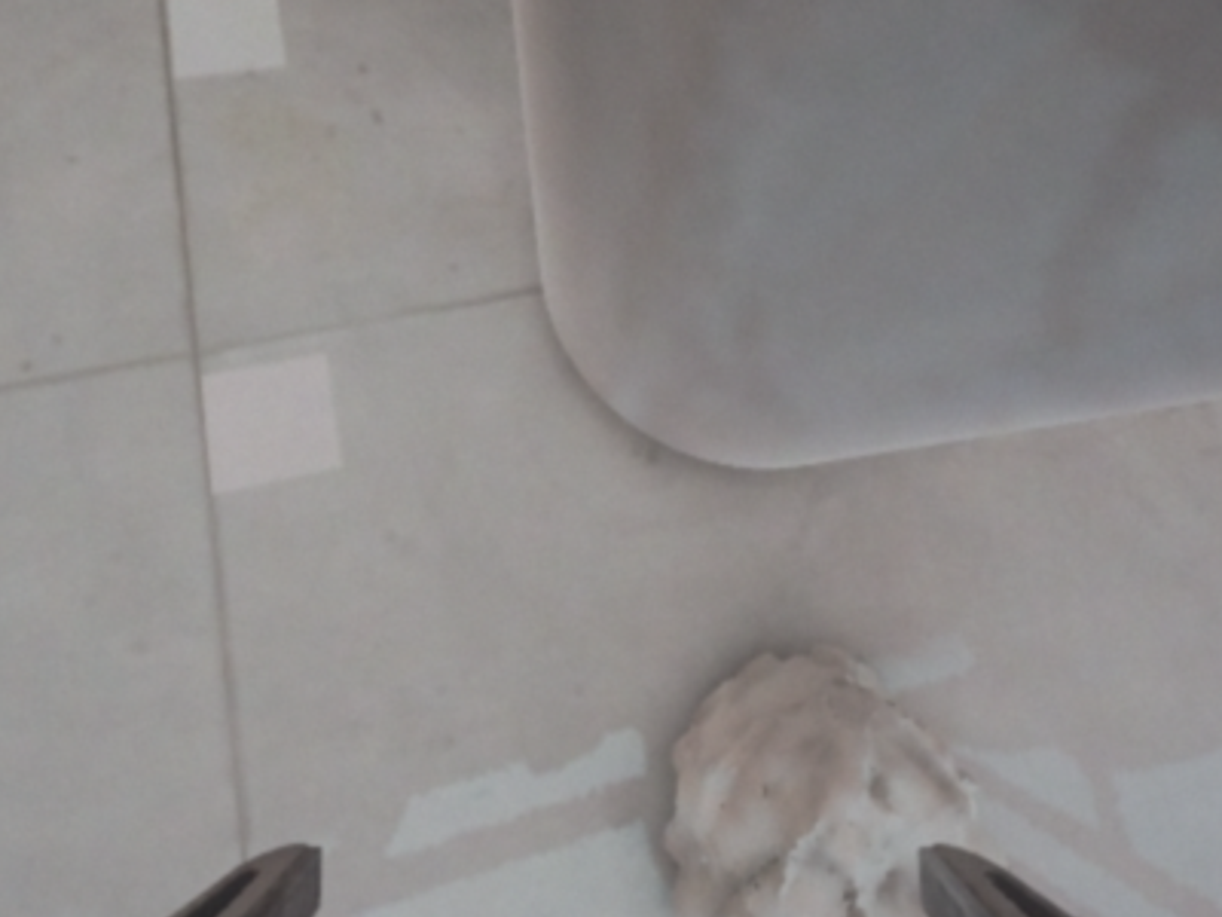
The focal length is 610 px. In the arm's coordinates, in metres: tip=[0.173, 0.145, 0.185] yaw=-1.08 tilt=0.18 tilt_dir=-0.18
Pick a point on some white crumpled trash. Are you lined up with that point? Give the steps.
White crumpled trash: pixel (777, 839)
Where the gripper would land: (572, 682)
Error right in the picture: about 0.046 m
Error up in the picture: about -0.021 m
Picture right, in the arm's axes = (cos(yaw), sin(yaw)) = (cos(-1.08), sin(-1.08)) = (0.471, -0.882)
Picture up, in the arm's axes = (-sin(yaw), cos(yaw)) = (0.882, 0.471)
Move = error right * picture right + error up * picture up = 0.046 * (0.471, -0.882) + (-0.021) * (0.882, 0.471) = (0.003, -0.050) m
Target = tip + move = (0.173, 0.145) + (0.003, -0.050) = (0.176, 0.095) m
Distance to move = sqrt(0.003^2 + (-0.050)^2) = 0.050 m
Lined up (within 0.02 m)? 0.050 >= 0.02, so no
